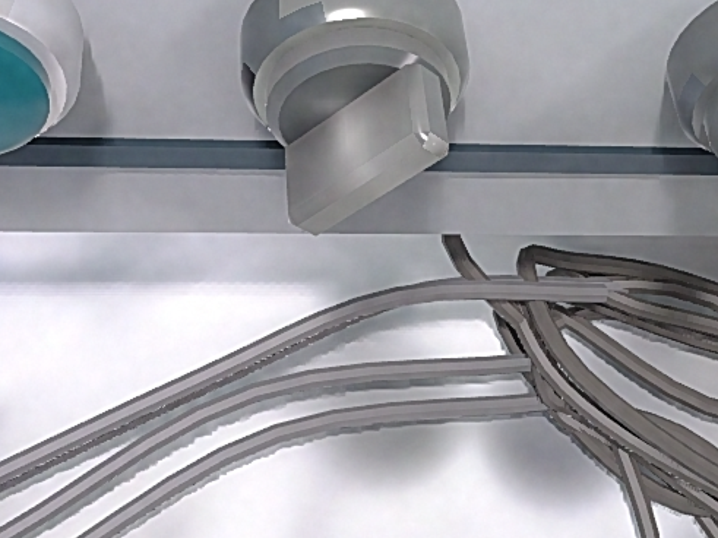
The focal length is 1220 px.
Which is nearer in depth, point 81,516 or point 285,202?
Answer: point 285,202
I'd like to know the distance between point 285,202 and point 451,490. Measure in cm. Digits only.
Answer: 7.0
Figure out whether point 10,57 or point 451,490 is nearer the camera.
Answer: point 10,57
